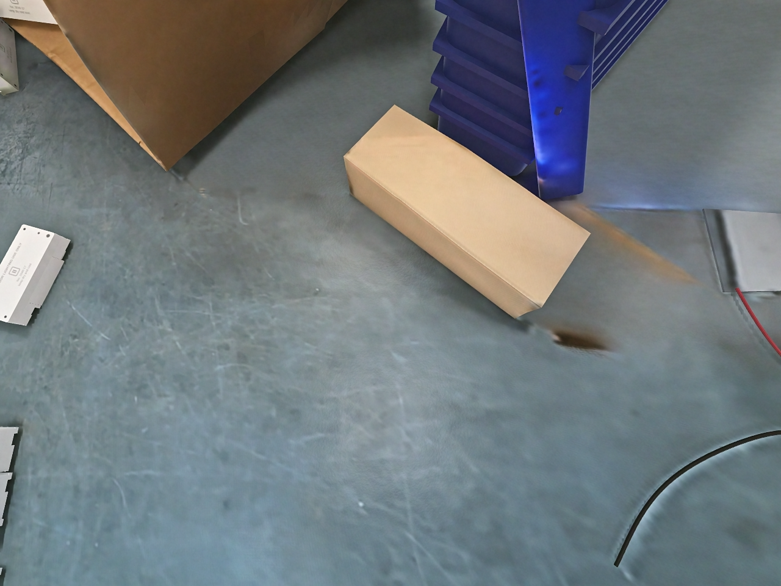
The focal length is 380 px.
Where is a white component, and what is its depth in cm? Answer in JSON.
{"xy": [22, 291], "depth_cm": 37.3}
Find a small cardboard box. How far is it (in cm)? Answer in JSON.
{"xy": [515, 229], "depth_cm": 32.5}
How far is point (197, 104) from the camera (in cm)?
37.2
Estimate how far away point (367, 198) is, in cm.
39.2
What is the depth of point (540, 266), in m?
0.32
